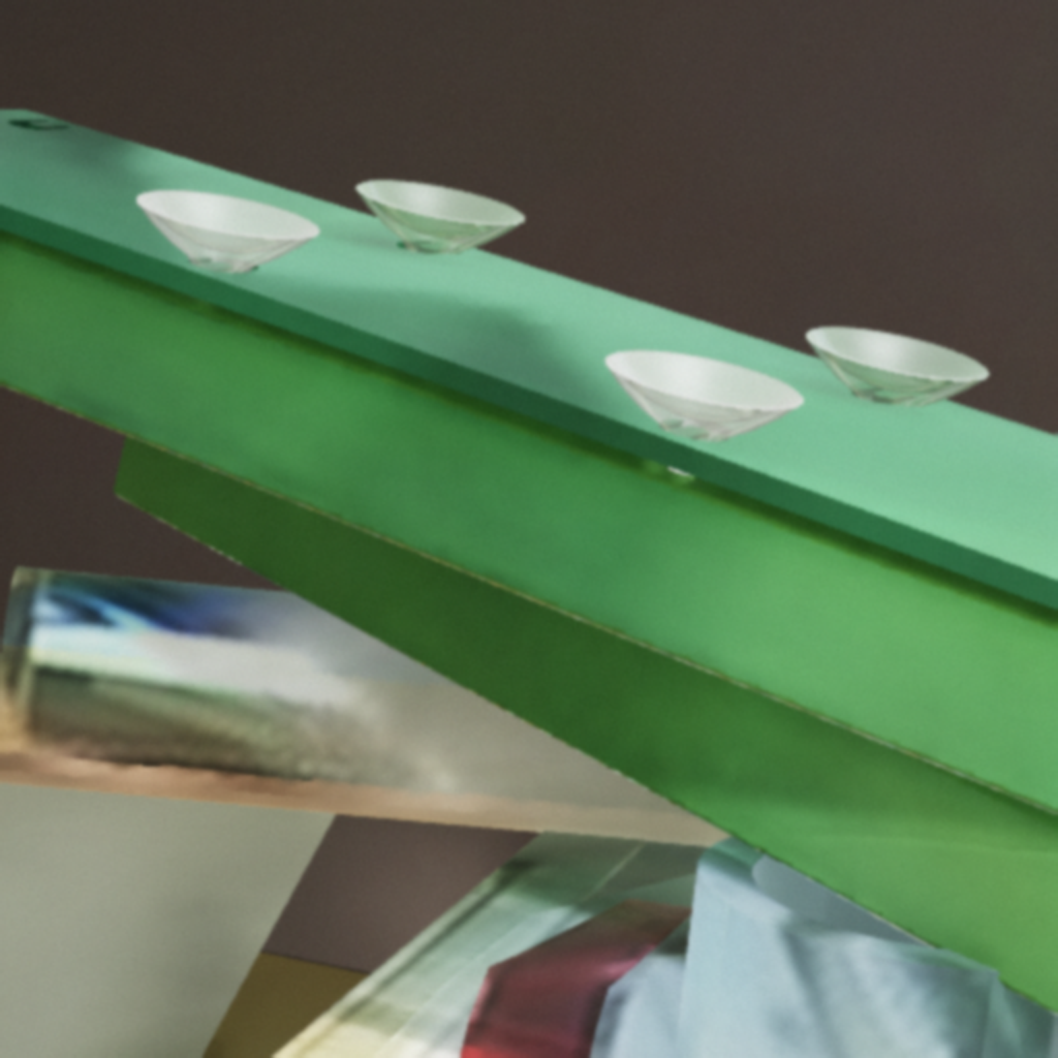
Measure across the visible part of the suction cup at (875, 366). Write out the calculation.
Real size ≈ 3.6 cm
Edges: (816, 354), (972, 386)
Size in pixels = √((972 − 816)² + (386 − 354)²) = 159 px
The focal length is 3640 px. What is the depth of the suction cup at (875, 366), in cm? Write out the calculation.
Distance = focal length × real size ÷ size in pixels = 3640 × 3.6 ÷ 159 = 82.4 cm
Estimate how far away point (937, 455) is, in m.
0.793
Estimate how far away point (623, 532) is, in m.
0.777
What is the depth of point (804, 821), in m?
0.781
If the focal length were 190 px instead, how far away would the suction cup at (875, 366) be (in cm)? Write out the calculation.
Distance = focal length × real size ÷ size in pixels = 190 × 3.6 ÷ 159 = 4.3 cm
